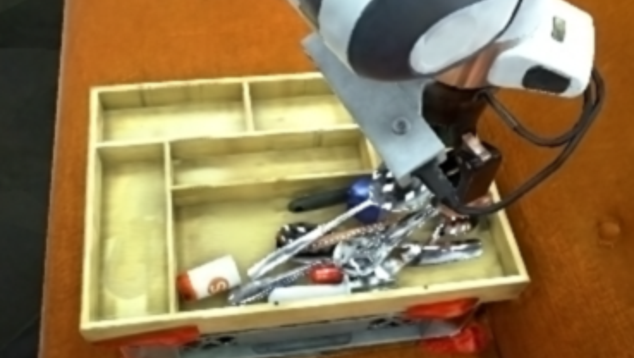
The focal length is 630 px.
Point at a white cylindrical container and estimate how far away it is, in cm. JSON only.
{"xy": [220, 281], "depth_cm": 62.7}
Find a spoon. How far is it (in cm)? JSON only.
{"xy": [368, 250], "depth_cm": 66.7}
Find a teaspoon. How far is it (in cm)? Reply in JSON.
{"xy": [397, 262], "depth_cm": 65.7}
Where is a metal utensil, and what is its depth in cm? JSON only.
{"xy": [380, 195], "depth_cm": 66.1}
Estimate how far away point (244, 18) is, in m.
1.039
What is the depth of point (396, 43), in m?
0.313
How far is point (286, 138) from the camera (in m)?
0.731
